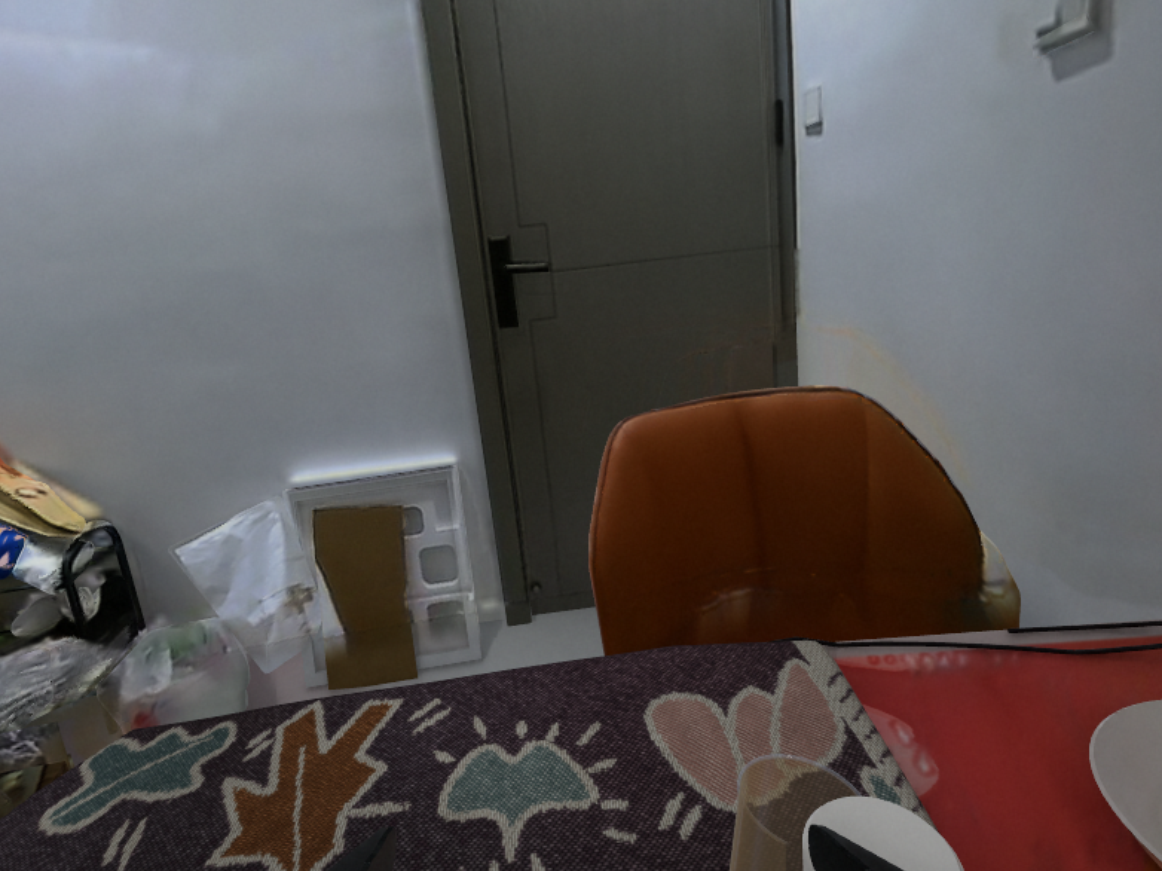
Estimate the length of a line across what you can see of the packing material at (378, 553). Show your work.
Actual size ≈ 51.6 cm
Endpoints: (368, 477), (396, 681)
Size in pixels = √((396 - 368)² + (681 - 477)²) = 206 px
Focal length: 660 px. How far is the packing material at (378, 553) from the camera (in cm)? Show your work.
Distance from the camera = focal length × actual size / size in pixels = 660 × 51.6 / 206 = 165.3 cm
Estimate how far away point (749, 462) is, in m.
0.827
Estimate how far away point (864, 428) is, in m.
0.806
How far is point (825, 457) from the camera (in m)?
0.811
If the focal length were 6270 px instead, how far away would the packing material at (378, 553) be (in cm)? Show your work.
Distance from the camera = focal length × actual size / size in pixels = 6270 × 51.6 / 206 = 1570.5 cm
